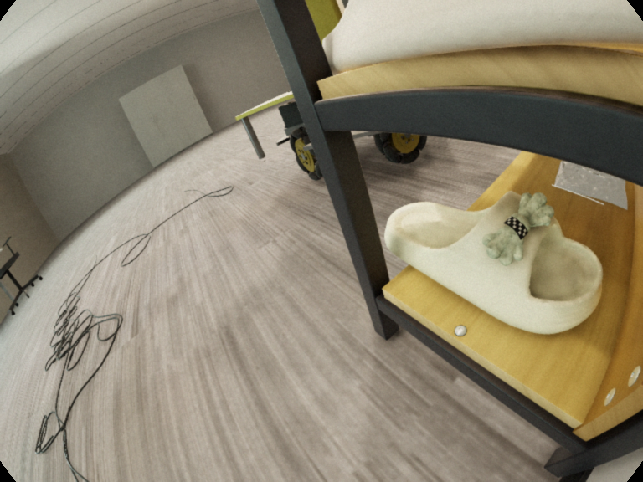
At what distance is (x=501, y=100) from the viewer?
70 mm

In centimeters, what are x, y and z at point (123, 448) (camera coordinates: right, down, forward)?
(-34.2, 35.9, 27.1)

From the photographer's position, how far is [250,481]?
0.220 meters

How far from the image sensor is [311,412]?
283 millimetres

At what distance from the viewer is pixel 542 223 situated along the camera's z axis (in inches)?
6.22

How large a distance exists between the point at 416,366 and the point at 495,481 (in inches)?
6.75

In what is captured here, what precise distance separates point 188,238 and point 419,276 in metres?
0.828

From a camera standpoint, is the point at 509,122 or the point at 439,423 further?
the point at 439,423

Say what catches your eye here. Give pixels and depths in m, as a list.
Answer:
- slipper (550,284): 0.165 m

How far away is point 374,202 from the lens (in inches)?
24.46

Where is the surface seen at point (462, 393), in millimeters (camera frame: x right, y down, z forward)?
(157, 170, 236)

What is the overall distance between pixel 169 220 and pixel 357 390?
118.8cm

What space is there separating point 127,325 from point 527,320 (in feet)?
2.655

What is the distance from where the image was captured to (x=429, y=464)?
0.617ft

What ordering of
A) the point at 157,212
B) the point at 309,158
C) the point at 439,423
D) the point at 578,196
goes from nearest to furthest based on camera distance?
1. the point at 439,423
2. the point at 578,196
3. the point at 309,158
4. the point at 157,212

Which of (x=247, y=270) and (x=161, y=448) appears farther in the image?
(x=247, y=270)

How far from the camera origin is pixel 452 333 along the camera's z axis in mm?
197

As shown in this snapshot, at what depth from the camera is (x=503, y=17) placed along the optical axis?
0.040m
